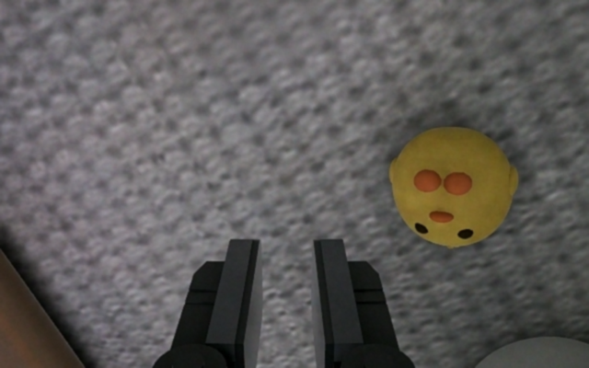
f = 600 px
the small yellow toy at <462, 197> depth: 16.1 cm.
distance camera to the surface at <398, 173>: 17.3 cm.
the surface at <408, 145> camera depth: 17.3 cm.
